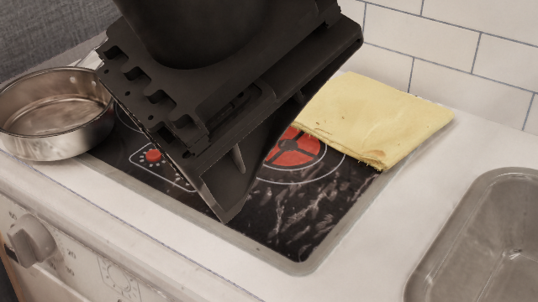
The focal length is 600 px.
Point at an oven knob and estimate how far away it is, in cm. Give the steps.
Position in the image: (30, 243)
Edge pixels: (21, 215), (42, 262)
Size in pixels = √((42 − 21)² + (262 − 215)²) = 51 px
Actual size ≈ 4.0 cm
Distance from the camera = focal length × actual size / size in pixels = 600 × 4.0 / 51 = 47.1 cm
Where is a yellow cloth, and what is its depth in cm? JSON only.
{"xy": [374, 133], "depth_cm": 46.7}
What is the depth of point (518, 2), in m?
0.437
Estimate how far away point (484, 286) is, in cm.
43.9
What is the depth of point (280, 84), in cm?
25.8
